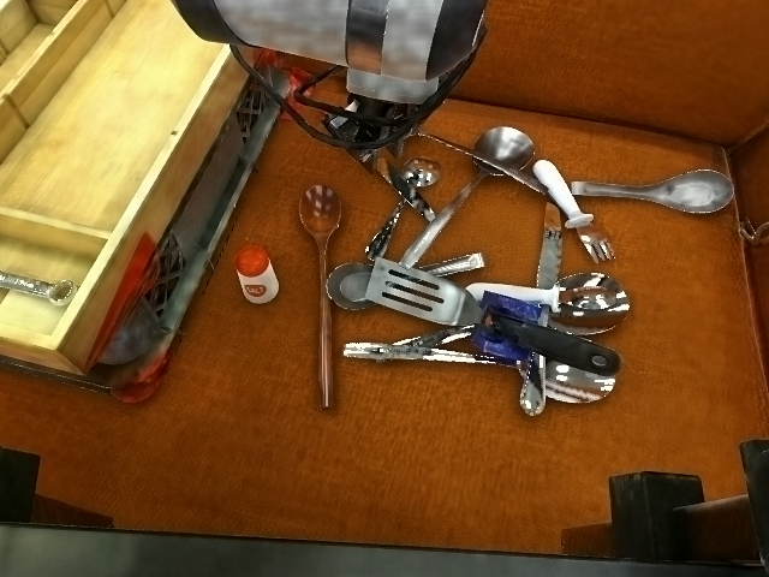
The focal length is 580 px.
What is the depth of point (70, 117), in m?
0.492
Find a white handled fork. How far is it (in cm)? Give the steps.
Pixel: (550, 176)
Opposite edges: (534, 164), (609, 259)
Apparent span = sqrt((609 - 534)^2 + (259 - 164)^2) = 121 px
Physical span ≈ 12.9 cm
Depth = focal length * physical span / apparent span = 580 * 12.9 / 121 = 61.8 cm
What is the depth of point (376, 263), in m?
0.536
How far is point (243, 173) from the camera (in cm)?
59.4
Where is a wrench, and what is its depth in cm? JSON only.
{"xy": [35, 286], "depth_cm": 39.7}
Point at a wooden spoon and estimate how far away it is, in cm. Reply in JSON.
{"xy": [317, 225], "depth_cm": 58.0}
